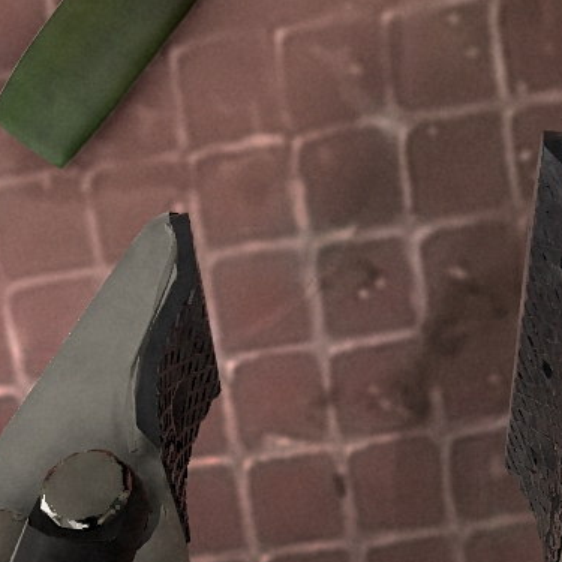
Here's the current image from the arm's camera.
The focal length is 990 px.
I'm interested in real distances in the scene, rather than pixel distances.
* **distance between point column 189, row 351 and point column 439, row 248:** 0.107 m
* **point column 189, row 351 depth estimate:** 0.118 m
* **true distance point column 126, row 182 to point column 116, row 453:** 0.126 m
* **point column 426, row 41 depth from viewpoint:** 0.207 m
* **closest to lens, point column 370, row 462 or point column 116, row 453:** point column 116, row 453
